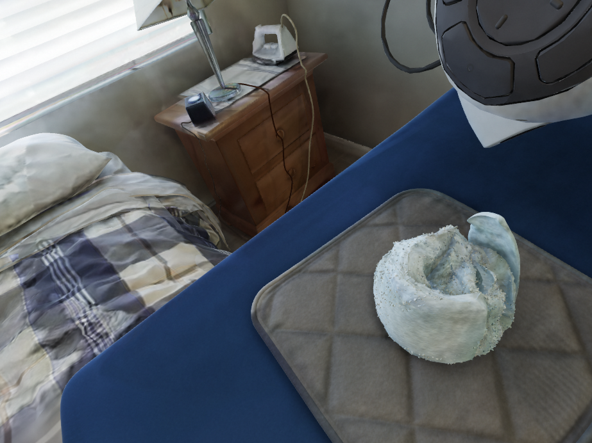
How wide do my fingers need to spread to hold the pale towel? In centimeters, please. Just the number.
8.6
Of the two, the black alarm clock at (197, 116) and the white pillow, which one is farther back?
black alarm clock
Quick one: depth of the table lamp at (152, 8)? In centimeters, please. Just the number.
89.1
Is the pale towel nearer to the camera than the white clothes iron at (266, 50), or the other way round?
pale towel
